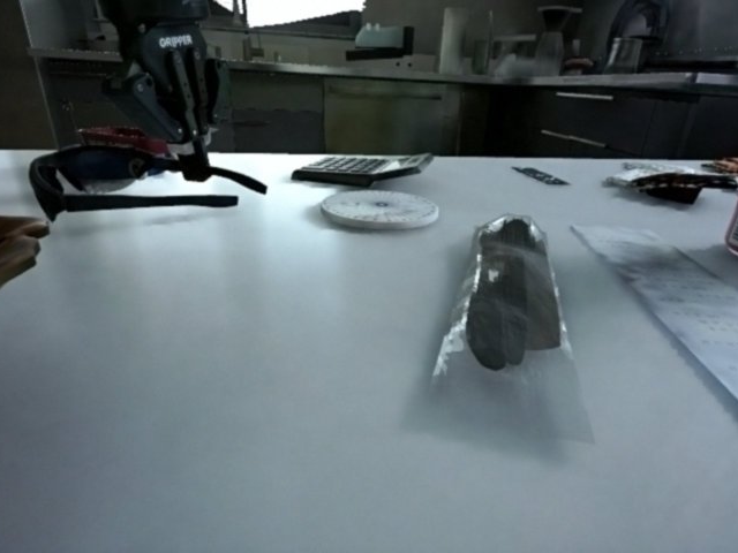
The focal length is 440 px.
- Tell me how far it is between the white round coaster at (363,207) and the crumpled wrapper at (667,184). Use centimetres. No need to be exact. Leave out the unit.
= 35
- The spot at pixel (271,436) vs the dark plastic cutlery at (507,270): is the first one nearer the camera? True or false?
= True
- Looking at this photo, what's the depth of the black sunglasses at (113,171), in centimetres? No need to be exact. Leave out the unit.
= 41
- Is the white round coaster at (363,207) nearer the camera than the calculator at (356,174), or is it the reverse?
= white round coaster
